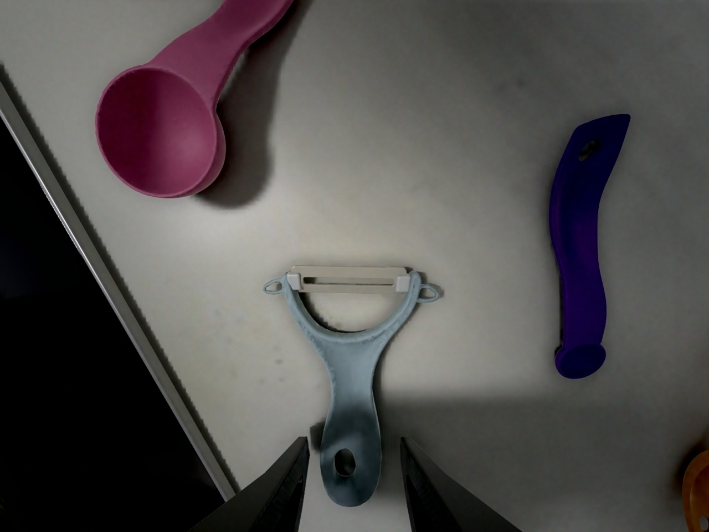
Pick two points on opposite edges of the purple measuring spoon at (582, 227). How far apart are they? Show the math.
Actual size ≈ 10.7 cm
Edges: (567, 377), (594, 119)
Apparent size = √((594 − 567)² + (377 − 119)²) = 259 px
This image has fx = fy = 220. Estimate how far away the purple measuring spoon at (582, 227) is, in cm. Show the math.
Distance from the camera = focal length × actual size / apparent size = 220 × 10.7 / 259 = 9.1 cm
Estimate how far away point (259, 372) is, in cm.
11.0
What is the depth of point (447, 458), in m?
0.116
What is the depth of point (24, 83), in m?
0.090
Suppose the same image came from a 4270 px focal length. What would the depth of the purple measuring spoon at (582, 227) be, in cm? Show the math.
Distance from the camera = focal length × actual size / apparent size = 4270 × 10.7 / 259 = 176.4 cm
